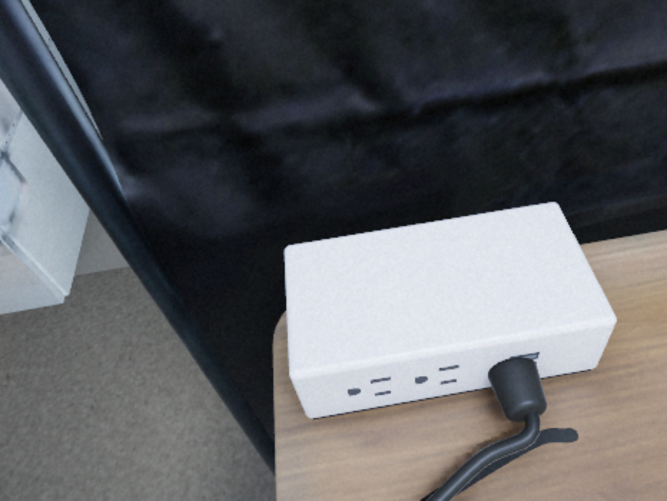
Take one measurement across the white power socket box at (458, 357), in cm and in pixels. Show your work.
Real size ≈ 13.6 cm
Endpoints: (293, 385), (611, 333)
Size in the image = sqrt((611 - 293)^2 + (385 - 333)^2) = 322 px
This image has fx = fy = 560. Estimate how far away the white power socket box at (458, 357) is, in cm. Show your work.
Depth = focal length * real size / size in the image = 560 * 13.6 / 322 = 23.7 cm
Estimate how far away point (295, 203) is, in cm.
31.5
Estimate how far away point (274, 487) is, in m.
1.070
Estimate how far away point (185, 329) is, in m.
0.372
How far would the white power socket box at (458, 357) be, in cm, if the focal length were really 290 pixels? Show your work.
Depth = focal length * real size / size in the image = 290 * 13.6 / 322 = 12.2 cm
